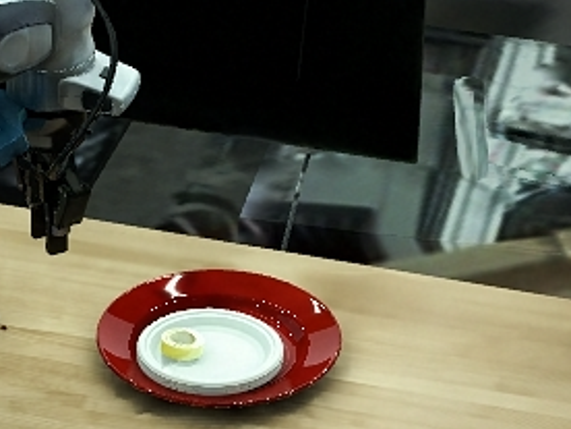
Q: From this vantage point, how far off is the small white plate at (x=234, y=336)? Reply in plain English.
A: Roughly 447 cm from the viewpoint.
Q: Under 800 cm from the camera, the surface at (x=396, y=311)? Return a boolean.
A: true
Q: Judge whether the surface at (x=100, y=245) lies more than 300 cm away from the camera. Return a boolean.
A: true
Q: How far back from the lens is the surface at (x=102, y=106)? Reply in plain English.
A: That's 415 cm.
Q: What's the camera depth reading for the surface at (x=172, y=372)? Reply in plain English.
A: The camera is 440 cm from the surface at (x=172, y=372).
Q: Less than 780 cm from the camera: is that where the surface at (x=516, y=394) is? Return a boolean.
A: true
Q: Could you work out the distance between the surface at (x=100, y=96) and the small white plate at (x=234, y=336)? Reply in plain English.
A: approx 42 cm
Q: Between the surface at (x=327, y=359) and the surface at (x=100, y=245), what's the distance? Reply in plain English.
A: About 36 cm, straight-line.
